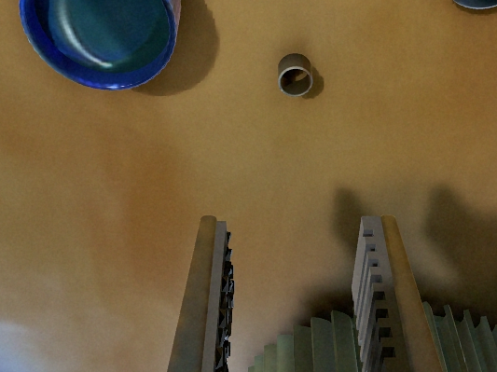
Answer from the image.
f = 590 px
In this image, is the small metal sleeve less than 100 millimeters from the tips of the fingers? Yep
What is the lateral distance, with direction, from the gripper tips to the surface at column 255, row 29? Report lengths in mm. 11 left
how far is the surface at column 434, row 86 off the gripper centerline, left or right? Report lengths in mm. 48 right
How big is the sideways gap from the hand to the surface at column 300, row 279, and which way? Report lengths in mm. 7 right
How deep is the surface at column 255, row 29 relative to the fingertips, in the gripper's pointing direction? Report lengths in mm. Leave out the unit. 76
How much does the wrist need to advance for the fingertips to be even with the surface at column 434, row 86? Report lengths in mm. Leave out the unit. 77
